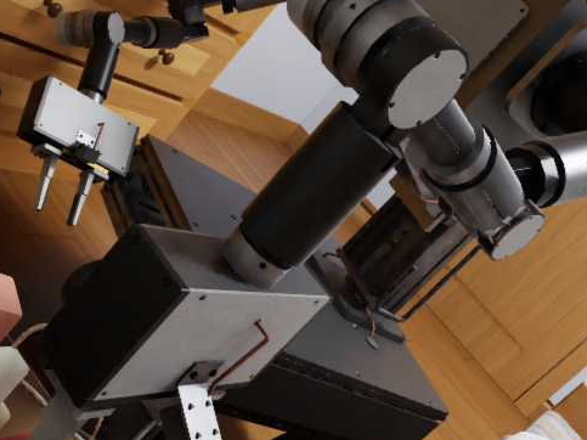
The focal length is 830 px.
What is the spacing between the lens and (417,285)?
1.547 m

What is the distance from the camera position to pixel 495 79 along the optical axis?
44.68 inches

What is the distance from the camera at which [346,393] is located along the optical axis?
4.231 ft

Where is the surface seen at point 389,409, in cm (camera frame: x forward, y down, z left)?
(136.9, 31.6, -16.0)

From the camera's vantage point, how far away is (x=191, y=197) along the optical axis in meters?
1.372

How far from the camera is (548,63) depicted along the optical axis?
43.22 inches

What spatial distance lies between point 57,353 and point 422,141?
0.812 ft

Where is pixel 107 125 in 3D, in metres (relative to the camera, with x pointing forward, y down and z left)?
(1.185, -0.132, 0.262)

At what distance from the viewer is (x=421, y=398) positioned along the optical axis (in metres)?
1.422

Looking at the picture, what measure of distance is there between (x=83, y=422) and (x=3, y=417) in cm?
9.6

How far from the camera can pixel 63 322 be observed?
1.315 feet

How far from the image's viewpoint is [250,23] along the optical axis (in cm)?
199.5

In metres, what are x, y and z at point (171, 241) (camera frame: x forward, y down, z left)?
(0.401, 0.011, 0.058)

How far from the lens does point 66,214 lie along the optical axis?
1876 millimetres
